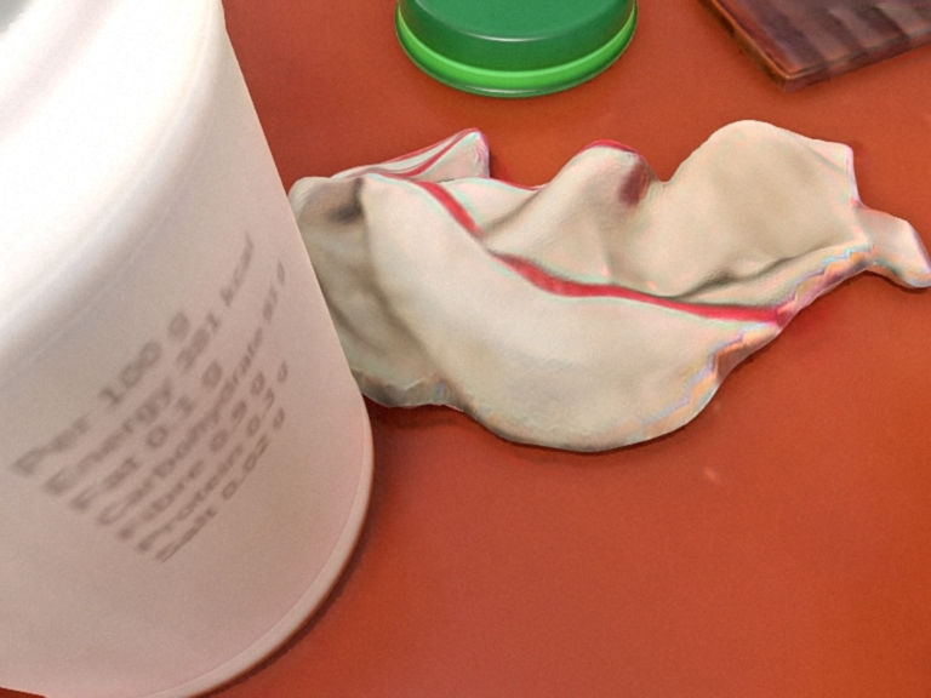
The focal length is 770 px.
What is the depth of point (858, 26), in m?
0.321
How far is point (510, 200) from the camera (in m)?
0.257
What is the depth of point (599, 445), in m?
0.233
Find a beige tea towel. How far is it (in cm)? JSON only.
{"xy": [438, 262], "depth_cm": 23.9}
